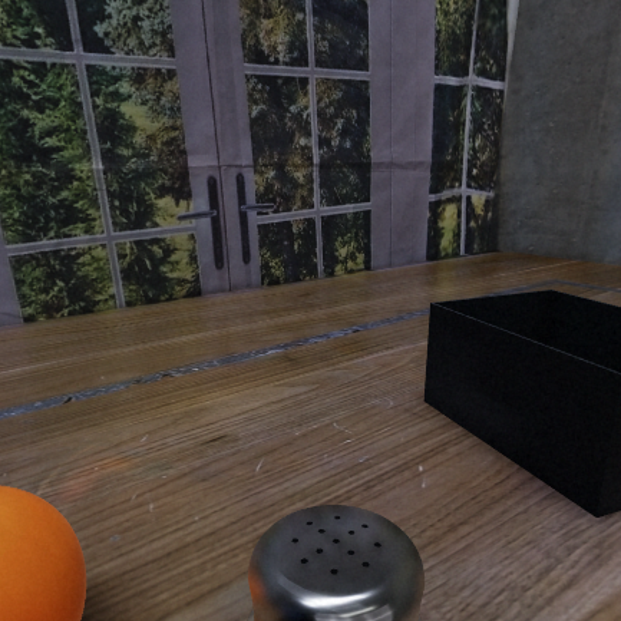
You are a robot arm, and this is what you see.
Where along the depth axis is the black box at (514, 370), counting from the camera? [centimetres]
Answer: ~31.7 cm
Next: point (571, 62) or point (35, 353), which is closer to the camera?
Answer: point (35, 353)
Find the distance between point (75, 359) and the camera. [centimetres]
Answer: ~51.5 cm
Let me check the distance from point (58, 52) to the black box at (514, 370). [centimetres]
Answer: ~59.1 cm
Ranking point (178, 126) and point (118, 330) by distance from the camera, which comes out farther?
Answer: point (178, 126)
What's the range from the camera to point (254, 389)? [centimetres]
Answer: ~43.9 cm
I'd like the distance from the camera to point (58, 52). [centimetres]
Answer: ~61.6 cm
